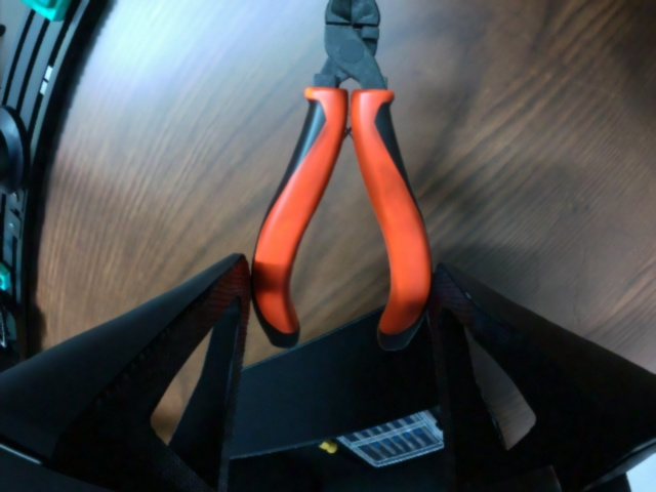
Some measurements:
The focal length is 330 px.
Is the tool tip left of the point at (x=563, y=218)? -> Yes.
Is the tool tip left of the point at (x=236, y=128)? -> No.
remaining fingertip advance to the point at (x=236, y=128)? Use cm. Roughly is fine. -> 9 cm.
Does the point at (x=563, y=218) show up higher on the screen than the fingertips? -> Yes.
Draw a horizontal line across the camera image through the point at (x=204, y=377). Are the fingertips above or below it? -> Above.
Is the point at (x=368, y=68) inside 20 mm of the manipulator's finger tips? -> No.
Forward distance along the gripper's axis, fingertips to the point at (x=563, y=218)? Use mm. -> 66 mm.
